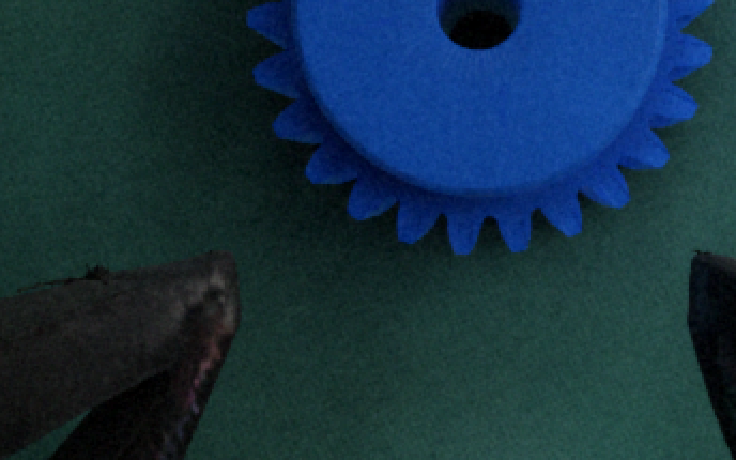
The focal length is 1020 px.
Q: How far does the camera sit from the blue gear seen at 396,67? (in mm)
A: 162 mm
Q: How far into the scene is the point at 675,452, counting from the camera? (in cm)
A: 20.4 cm
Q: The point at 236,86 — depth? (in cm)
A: 21.2 cm
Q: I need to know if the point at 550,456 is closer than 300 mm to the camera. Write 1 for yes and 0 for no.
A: 1
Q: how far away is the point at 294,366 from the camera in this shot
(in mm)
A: 213 mm
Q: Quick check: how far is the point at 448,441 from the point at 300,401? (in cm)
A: 3.2 cm
